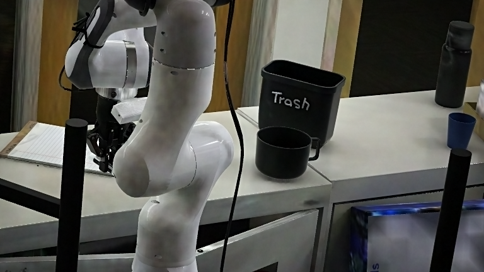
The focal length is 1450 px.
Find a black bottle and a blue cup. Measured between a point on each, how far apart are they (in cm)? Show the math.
Black bottle: at (456, 85), depth: about 381.6 cm
Blue cup: at (461, 120), depth: about 359.4 cm
Gap across the image: about 9.6 cm
Depth gap = 381.6 - 359.4 = 22.2 cm
Straight-line distance = sqrt(gap across the image^2 + depth gap^2) = sqrt(9.6^2 + 22.2^2) = 24.2 cm
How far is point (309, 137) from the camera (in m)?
3.310
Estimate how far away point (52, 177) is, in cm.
315.8
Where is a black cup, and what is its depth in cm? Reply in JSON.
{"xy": [289, 150], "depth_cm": 323.2}
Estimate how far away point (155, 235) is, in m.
2.627
